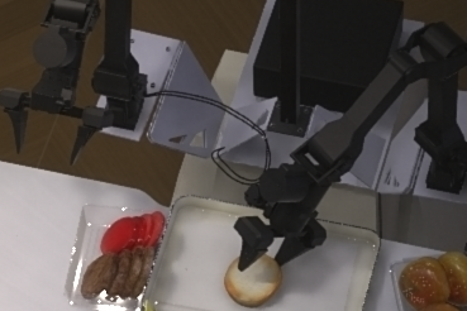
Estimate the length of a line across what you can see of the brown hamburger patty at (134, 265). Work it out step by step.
Real size ≈ 9.1 cm
Edges: (127, 297), (140, 245)
Apparent size = sqrt((140 - 127)^2 + (297 - 245)^2) = 54 px
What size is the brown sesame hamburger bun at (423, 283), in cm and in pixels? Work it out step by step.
Real size ≈ 8.3 cm
Edges: (401, 292), (446, 274)
Apparent size = sqrt((446 - 401)^2 + (292 - 274)^2) = 48 px
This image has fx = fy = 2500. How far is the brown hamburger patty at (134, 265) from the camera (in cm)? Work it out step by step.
Depth = focal length * real size / apparent size = 2500 * 9.1 / 54 = 421.3 cm
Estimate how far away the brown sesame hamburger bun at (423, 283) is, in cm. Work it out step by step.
Depth = focal length * real size / apparent size = 2500 * 8.3 / 48 = 432.3 cm
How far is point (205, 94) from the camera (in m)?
4.699
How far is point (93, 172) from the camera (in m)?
5.470
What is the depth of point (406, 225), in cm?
491.2
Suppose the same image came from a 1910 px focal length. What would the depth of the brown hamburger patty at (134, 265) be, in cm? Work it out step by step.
Depth = focal length * real size / apparent size = 1910 * 9.1 / 54 = 321.9 cm
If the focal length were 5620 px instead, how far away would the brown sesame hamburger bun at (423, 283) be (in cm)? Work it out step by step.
Depth = focal length * real size / apparent size = 5620 * 8.3 / 48 = 971.8 cm
